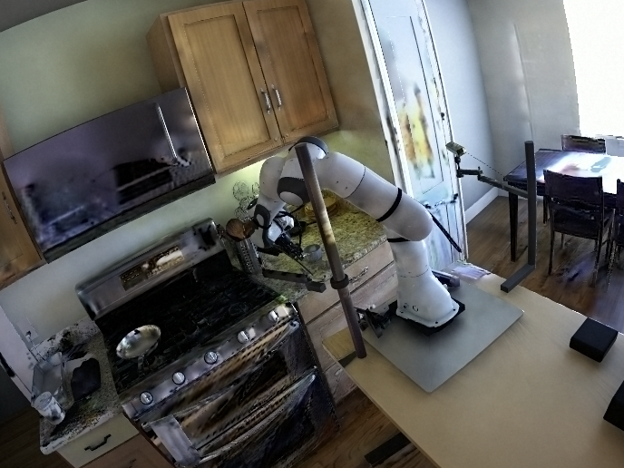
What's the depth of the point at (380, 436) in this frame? Roughly 166 cm.
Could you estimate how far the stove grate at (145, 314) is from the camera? I'd estimate 158 cm.
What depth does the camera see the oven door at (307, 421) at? The oven door at (307, 421) sits about 155 cm away.
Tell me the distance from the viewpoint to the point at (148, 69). The camera is 150 cm from the point at (148, 69).
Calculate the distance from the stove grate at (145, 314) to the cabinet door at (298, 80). About 135 cm, straight-line.
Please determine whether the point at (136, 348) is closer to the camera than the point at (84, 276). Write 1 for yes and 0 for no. 1
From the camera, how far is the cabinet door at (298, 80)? Roughly 165 cm from the viewpoint.
